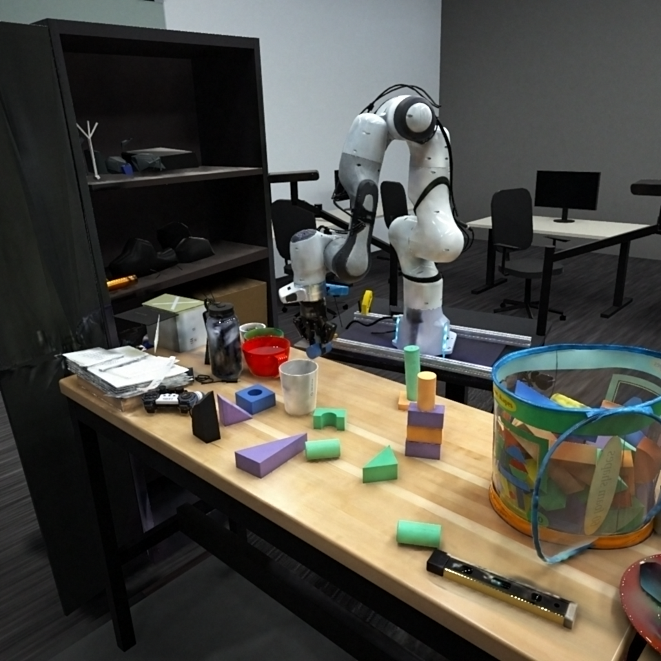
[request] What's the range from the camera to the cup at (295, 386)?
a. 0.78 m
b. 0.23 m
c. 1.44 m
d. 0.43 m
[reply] c
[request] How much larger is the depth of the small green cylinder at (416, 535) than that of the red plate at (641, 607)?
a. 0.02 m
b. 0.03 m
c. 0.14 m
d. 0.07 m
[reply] c
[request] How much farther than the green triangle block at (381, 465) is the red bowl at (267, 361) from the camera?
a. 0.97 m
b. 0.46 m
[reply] b
